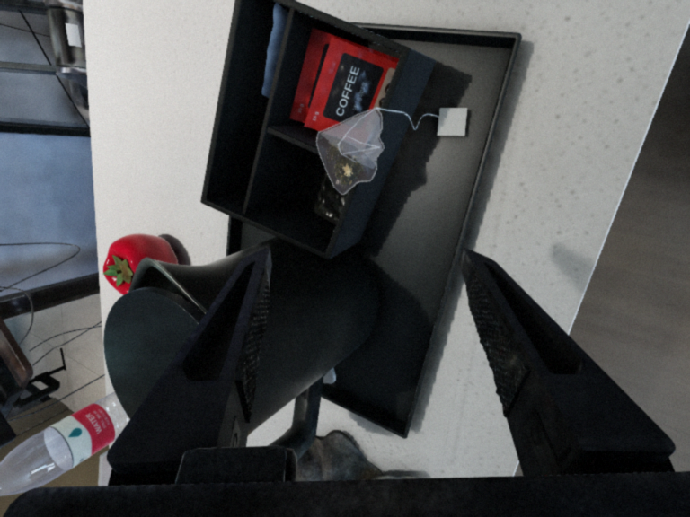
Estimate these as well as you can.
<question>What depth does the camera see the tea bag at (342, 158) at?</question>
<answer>Approximately 9.9 inches</answer>
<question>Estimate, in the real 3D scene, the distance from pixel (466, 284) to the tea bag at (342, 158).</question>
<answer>Approximately 6.0 inches</answer>
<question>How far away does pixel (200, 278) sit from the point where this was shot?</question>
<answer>Approximately 9.3 inches</answer>
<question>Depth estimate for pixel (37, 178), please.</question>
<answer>Approximately 56.2 inches</answer>
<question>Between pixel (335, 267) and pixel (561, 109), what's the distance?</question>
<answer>Approximately 8.0 inches</answer>
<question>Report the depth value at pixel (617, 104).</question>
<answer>Approximately 10.0 inches</answer>
